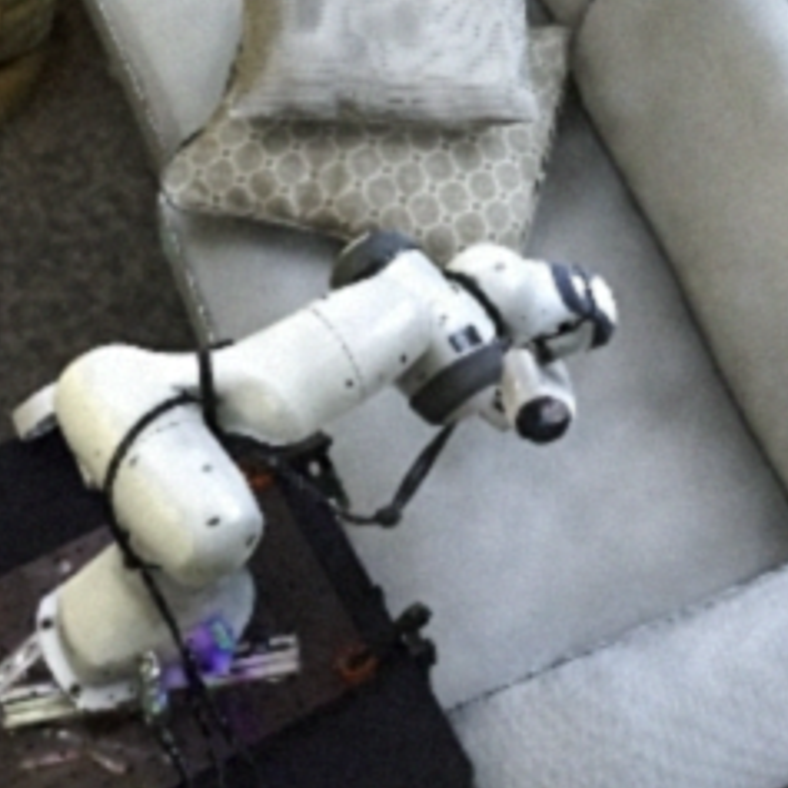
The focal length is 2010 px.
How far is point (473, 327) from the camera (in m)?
2.07
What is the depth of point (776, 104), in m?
2.66
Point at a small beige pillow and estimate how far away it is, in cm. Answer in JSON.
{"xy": [337, 18], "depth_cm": 274.6}
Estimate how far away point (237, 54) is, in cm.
293.9
